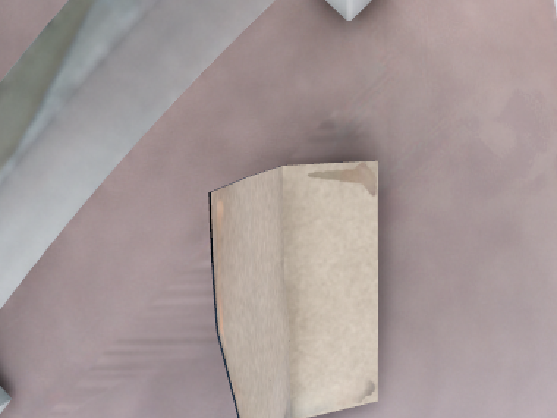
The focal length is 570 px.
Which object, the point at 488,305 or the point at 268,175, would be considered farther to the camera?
the point at 488,305

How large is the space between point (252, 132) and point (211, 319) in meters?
0.09

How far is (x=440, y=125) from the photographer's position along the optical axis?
245 millimetres

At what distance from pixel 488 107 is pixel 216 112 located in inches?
4.85

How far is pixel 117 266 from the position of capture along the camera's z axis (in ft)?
0.87

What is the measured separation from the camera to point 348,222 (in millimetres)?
234

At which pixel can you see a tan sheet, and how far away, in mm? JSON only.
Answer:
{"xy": [282, 336], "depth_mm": 215}

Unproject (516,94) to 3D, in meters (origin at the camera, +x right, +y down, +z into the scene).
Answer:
(0.107, -0.054, 0.241)

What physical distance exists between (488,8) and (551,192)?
9.0cm

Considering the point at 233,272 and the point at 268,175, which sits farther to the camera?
the point at 268,175

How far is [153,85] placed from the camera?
137 millimetres

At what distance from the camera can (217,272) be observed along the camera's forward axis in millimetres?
144

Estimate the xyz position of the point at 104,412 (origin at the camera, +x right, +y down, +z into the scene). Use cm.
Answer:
(-8.9, 10.2, 26.7)

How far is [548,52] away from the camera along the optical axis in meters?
0.24

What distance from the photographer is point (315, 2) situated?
0.821 feet

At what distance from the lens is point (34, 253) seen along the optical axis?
0.514 ft

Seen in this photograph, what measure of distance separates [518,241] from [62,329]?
0.22m
